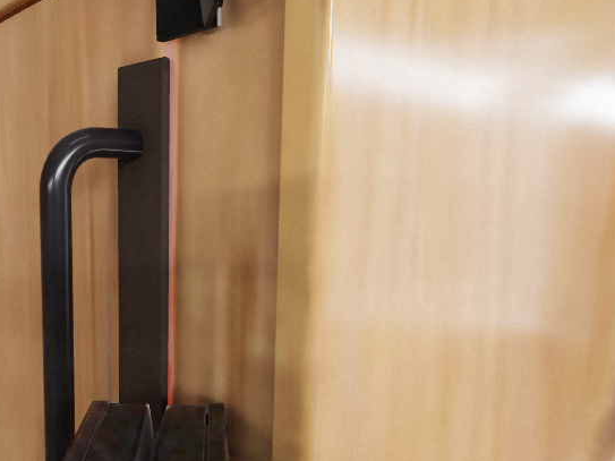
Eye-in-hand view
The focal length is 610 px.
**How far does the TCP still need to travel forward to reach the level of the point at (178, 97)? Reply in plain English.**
Approximately 25 mm.

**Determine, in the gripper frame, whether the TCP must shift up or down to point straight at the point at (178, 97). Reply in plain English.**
The gripper should go up.

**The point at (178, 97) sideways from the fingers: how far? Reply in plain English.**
It comes to 5 mm right.

